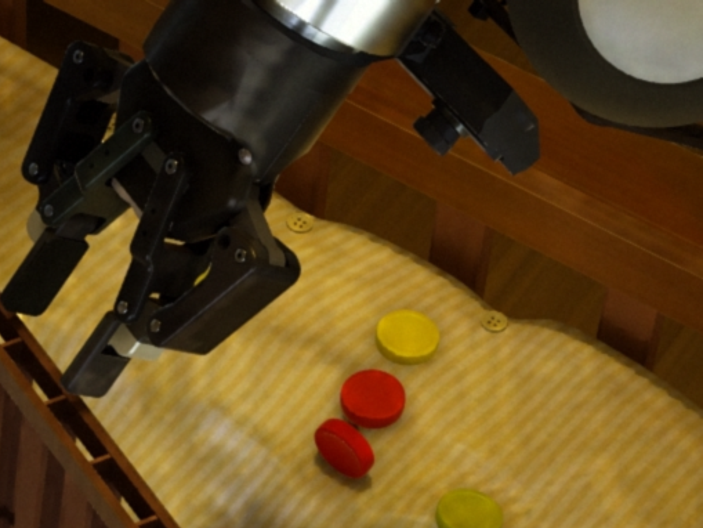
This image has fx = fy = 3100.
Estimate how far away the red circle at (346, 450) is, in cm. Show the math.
True span ≈ 3.2 cm
Endpoints: (320, 424), (368, 472)
Span in pixels = √((368 - 320)² + (472 - 424)²) = 68 px
Depth = focal length × true span / span in pixels = 3100 × 3.2 / 68 = 145.9 cm
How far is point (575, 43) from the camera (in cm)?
102.1
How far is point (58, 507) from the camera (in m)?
1.245
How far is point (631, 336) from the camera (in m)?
1.563
